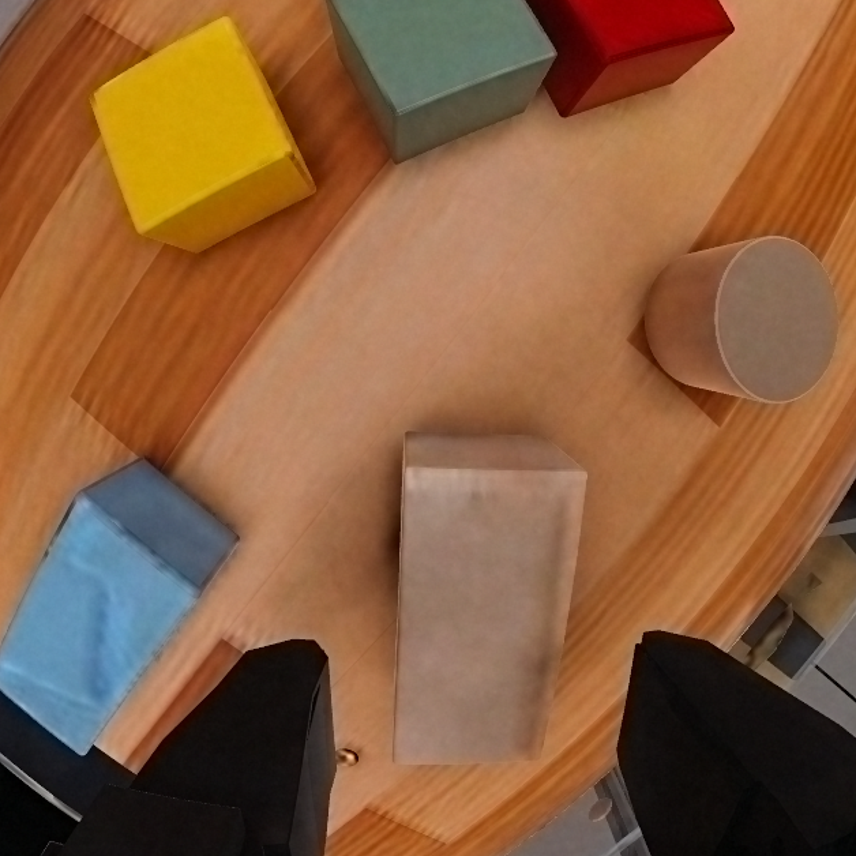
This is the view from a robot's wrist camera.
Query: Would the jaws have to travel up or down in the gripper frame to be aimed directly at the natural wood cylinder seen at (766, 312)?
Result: Up.
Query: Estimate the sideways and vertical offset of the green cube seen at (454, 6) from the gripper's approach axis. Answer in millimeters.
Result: Left by 4 millimeters, up by 109 millimeters.
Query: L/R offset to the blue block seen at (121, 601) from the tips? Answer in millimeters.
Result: Left by 63 millimeters.
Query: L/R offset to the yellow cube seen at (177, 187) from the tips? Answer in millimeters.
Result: Left by 47 millimeters.
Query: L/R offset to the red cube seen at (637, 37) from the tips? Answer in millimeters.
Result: Right by 27 millimeters.
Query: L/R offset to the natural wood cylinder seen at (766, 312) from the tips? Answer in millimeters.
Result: Right by 49 millimeters.
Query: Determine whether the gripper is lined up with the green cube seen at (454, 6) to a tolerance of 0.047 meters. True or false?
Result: False.
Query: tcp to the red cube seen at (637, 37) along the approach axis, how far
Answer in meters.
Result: 0.013 meters.
